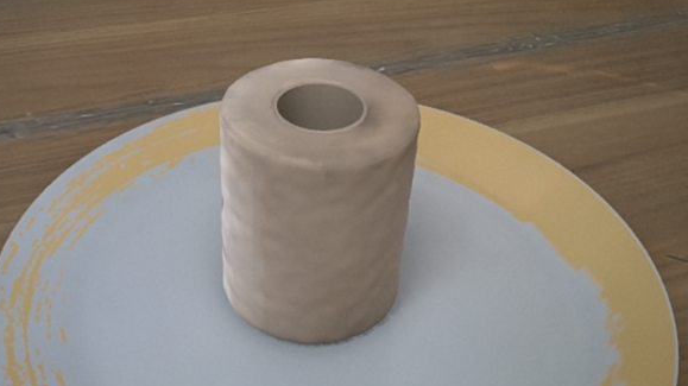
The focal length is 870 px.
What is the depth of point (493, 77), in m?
0.504
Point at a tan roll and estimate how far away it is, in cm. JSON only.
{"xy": [302, 215], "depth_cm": 29.1}
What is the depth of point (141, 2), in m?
0.568
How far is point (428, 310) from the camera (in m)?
0.345
